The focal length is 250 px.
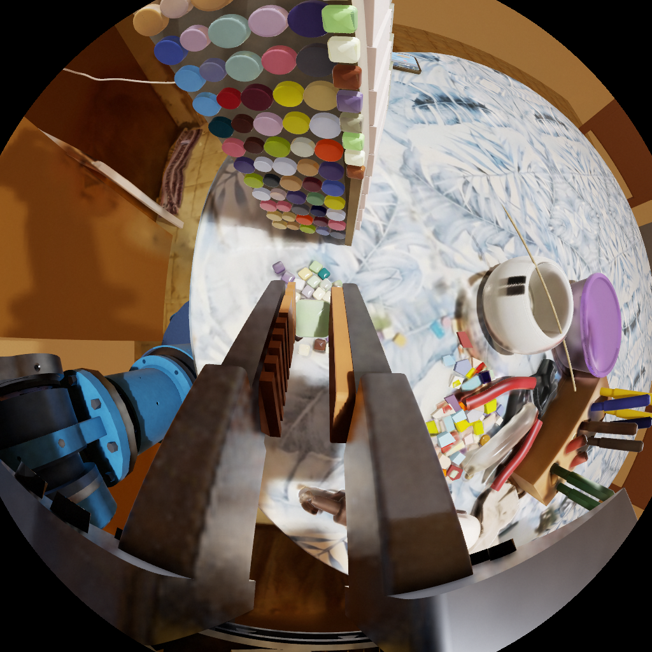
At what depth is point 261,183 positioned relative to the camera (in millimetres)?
164

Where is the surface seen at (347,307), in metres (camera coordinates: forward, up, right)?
(0.057, 0.004, 0.005)

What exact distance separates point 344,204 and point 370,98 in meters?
0.089

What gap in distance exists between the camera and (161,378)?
27.7 centimetres

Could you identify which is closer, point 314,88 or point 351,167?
point 314,88

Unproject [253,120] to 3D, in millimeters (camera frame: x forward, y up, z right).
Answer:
(100, 109, -39)

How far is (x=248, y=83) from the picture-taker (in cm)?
7.5

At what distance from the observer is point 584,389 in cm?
21.9

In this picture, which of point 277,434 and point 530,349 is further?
point 530,349

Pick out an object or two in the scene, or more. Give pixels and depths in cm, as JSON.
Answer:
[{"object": "clear plastic bottle", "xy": [477, 464], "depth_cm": 23.6}, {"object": "red handled tile nippers", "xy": [543, 386], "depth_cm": 24.8}, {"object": "black smartphone", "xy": [408, 60], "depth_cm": 27.4}]

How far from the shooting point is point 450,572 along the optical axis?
0.012 meters

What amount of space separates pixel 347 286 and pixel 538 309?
313 mm

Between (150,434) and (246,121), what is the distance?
29.8 cm

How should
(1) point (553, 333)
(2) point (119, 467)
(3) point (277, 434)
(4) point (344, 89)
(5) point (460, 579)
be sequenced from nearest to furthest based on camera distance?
1. (5) point (460, 579)
2. (3) point (277, 434)
3. (4) point (344, 89)
4. (2) point (119, 467)
5. (1) point (553, 333)

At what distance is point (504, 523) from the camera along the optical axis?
239mm

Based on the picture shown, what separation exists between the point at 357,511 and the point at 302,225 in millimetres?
243

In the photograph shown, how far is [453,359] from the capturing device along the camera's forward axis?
0.847ft

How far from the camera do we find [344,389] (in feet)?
0.121
